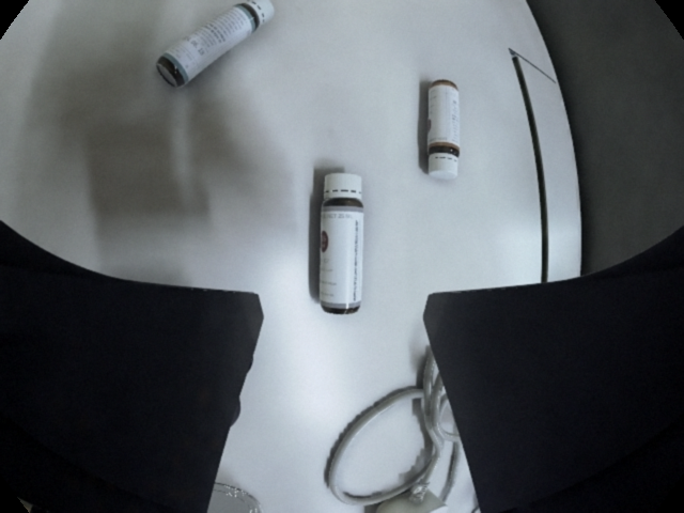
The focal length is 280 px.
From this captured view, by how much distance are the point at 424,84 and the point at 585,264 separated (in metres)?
0.412

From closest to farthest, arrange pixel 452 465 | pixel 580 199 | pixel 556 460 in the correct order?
pixel 556 460 < pixel 452 465 < pixel 580 199

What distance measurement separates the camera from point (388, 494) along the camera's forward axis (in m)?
0.207

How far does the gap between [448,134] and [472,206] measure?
73 millimetres

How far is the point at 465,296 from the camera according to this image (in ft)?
0.203

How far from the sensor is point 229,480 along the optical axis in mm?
150

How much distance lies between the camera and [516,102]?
0.248m

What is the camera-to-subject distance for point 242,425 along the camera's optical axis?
0.504ft

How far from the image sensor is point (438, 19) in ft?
0.643

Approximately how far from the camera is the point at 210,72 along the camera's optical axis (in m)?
0.130

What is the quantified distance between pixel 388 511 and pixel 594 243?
0.484 meters

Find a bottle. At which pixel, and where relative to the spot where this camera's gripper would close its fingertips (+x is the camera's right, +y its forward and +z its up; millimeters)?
[345,282], offset (2, 56, 3)

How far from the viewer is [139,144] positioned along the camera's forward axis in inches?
4.68

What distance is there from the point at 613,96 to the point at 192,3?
1.794 feet

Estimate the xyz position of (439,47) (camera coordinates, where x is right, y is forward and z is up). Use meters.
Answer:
(0.091, 0.197, 0.194)

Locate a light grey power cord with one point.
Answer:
(432, 408)

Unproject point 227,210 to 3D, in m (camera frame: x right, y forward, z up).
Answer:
(-0.063, 0.144, 0.026)

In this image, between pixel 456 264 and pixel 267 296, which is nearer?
pixel 267 296

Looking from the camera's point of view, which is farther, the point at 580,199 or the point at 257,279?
the point at 580,199
